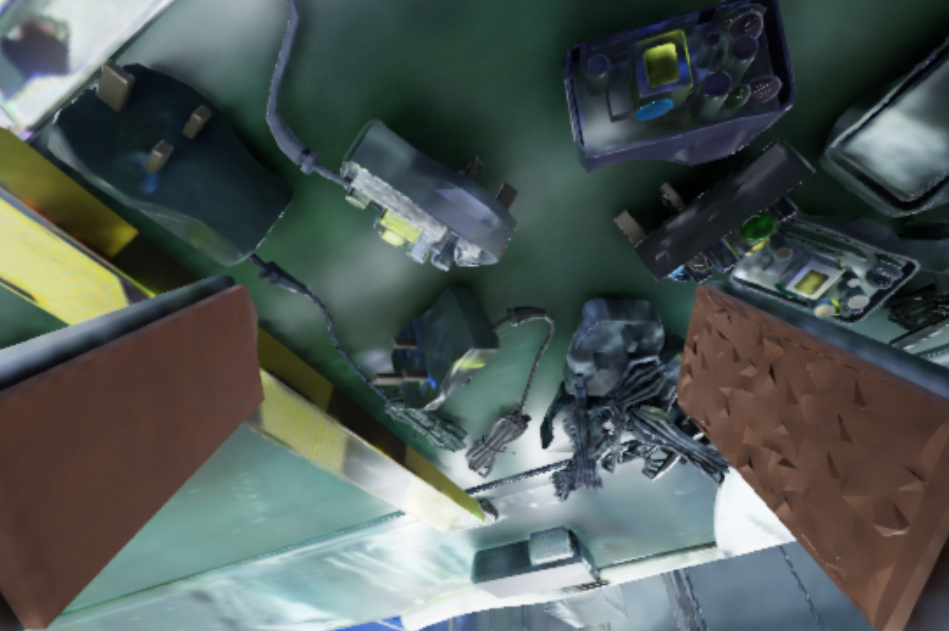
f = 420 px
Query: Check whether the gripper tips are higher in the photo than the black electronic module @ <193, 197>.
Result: No.
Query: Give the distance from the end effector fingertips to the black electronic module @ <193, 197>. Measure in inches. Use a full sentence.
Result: From the fingertips, the distance to the black electronic module @ <193, 197> comes to 5.8 inches.
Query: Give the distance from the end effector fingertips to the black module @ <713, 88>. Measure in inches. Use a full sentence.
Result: From the fingertips, the distance to the black module @ <713, 88> comes to 4.8 inches.
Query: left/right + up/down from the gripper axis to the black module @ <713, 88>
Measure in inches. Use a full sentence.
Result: In gripper coordinates, pointing the fingers straight at the black module @ <713, 88> calls for a shift of 3.0 inches to the right and 2.3 inches up.
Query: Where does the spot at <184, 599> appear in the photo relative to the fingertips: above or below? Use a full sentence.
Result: The spot at <184, 599> appears below the fingertips in the photo.
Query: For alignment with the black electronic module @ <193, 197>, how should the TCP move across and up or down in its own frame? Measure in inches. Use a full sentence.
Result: The alignment correction needed for the black electronic module @ <193, 197> in the gripper's own frame is 4.3 inches to the left and 0.9 inches up.
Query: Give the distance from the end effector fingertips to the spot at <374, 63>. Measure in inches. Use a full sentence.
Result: From the fingertips, the distance to the spot at <374, 63> comes to 5.8 inches.
